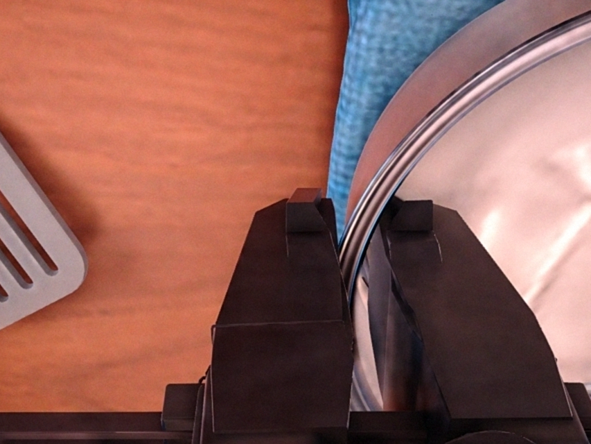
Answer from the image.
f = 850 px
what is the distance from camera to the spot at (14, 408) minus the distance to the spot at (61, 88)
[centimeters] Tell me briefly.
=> That's about 4.2 cm.
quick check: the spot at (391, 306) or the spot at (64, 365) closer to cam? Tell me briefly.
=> That's the spot at (391, 306).
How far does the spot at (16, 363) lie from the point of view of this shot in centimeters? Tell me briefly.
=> It's 18.3 cm away.
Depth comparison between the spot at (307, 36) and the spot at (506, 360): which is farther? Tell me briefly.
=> the spot at (307, 36)
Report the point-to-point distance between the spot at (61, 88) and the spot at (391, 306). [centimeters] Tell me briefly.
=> Best guess: 7.4 cm.
